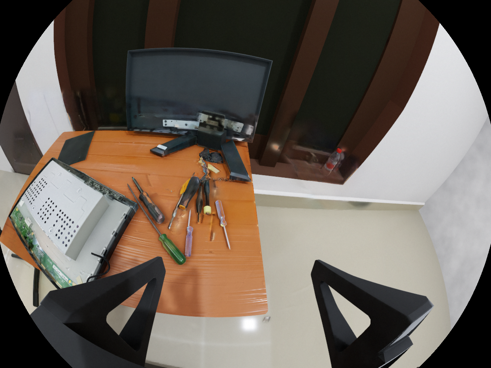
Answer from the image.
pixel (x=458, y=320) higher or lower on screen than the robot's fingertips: lower
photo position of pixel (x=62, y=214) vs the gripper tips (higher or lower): higher
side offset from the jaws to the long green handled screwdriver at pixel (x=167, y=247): left by 11.9 centimetres
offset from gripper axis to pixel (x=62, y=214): left by 32.5 centimetres, down by 2.5 centimetres
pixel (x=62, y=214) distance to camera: 18.6 centimetres
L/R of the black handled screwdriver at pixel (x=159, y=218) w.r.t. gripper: left
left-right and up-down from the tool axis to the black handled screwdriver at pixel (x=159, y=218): left by 14.3 centimetres, down by 5.7 centimetres
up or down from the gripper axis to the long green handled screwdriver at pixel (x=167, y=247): down
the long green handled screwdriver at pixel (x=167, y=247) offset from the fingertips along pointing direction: 13.7 centimetres
